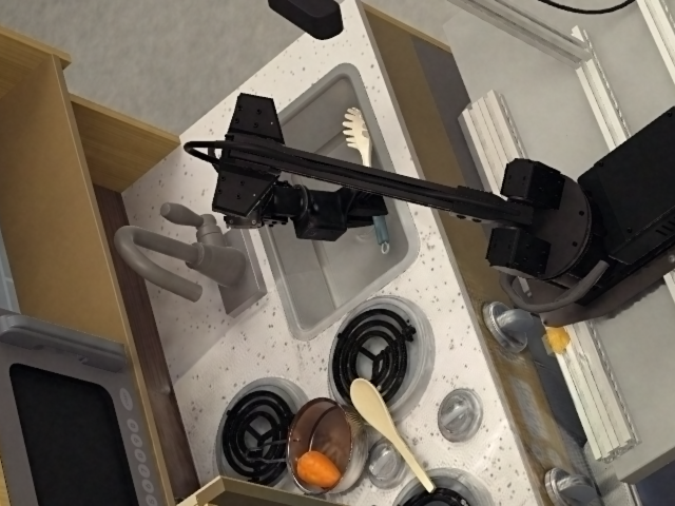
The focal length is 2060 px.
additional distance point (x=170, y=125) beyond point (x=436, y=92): 1.0 m
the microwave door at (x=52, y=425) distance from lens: 1.8 m
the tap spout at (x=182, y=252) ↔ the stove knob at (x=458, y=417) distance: 0.4 m
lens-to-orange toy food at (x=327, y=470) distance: 2.0 m
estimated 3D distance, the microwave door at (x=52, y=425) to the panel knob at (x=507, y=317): 0.5 m
